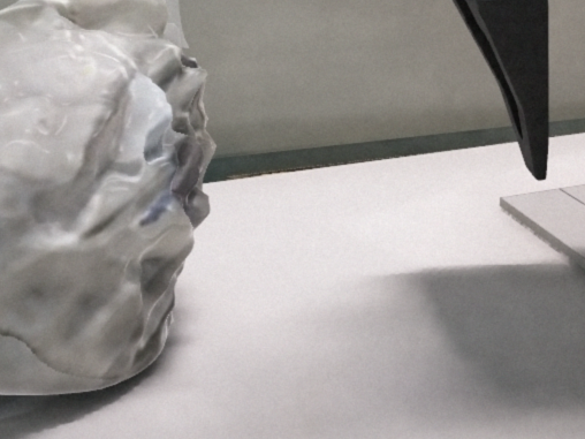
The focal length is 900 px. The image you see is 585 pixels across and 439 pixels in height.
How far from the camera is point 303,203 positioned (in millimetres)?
434

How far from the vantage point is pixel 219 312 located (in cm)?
33.5

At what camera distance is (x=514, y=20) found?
10.42 inches

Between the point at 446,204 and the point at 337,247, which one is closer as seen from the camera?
the point at 337,247

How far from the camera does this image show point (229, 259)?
37.8 cm

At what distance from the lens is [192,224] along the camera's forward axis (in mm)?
301

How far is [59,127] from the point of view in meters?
0.27

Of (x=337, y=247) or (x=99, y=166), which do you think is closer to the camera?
(x=99, y=166)

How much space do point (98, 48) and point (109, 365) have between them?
10.0cm

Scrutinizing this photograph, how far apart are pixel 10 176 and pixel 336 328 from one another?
0.412 feet

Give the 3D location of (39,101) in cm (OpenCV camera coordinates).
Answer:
(-7.3, -3.4, 26.3)

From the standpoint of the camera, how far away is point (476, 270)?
354mm

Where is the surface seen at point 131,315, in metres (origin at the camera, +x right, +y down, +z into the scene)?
(-0.049, 0.029, 0.280)

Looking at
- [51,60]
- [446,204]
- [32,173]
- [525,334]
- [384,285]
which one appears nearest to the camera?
[32,173]

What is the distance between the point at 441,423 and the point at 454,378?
24 millimetres

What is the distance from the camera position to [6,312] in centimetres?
26.0

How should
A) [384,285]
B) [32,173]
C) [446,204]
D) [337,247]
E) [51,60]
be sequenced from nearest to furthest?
[32,173]
[51,60]
[384,285]
[337,247]
[446,204]

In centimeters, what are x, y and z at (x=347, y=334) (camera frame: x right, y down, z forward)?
(1.9, 4.0, 31.3)

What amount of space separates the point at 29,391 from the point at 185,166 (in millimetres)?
84

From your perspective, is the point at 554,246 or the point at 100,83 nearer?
the point at 100,83

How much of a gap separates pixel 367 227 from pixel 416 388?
0.431 ft

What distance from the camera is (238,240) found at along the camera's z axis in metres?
0.40

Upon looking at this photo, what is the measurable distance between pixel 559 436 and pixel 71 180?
0.15 m
